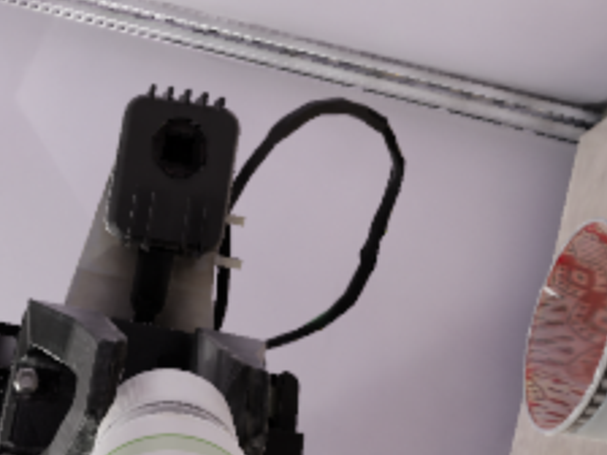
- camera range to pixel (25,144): 81.9 centimetres
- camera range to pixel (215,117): 23.6 centimetres
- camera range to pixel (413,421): 79.4 centimetres
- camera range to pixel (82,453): 14.7 centimetres
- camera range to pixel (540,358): 51.5 centimetres
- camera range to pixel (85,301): 24.7 centimetres
